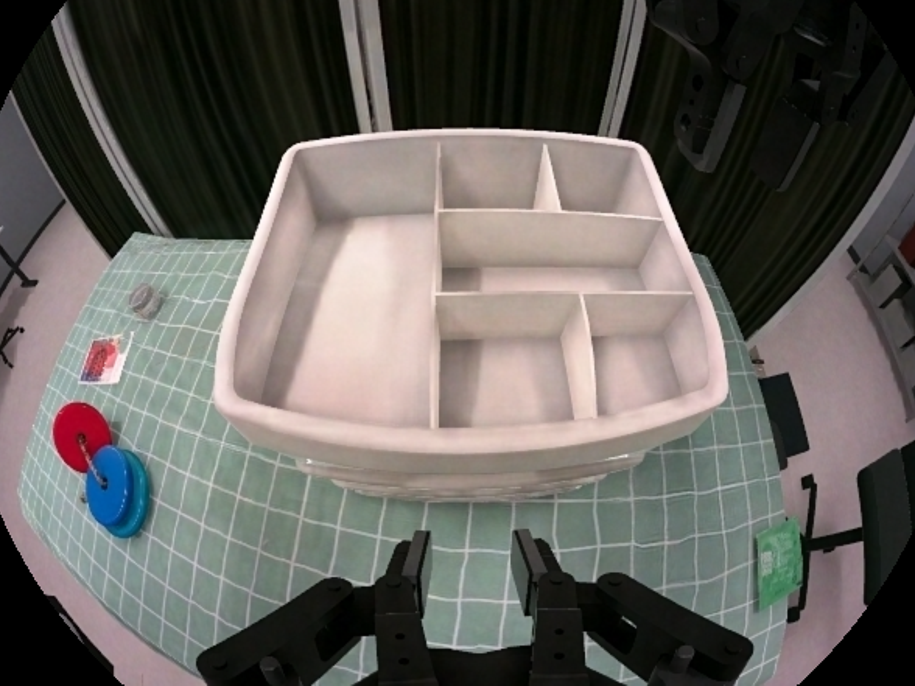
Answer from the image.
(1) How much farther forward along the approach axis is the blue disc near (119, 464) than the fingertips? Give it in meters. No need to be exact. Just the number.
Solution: 0.12
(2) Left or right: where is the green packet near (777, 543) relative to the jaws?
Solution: right
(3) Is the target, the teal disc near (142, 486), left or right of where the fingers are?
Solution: left
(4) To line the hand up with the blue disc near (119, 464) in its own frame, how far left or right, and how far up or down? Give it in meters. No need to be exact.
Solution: left: 0.41, down: 0.06
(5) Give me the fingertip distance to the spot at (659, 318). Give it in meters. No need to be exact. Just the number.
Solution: 0.14
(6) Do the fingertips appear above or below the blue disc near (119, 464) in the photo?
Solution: below
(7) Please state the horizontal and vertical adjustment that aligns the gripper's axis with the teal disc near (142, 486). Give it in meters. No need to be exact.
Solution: left: 0.37, down: 0.08
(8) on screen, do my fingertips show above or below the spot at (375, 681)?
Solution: above
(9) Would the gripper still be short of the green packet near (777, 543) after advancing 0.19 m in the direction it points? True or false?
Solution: false
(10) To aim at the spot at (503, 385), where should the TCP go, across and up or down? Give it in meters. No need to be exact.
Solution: right: 0.01, up: 0.07
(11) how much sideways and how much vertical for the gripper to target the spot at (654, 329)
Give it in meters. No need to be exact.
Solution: right: 0.09, up: 0.10
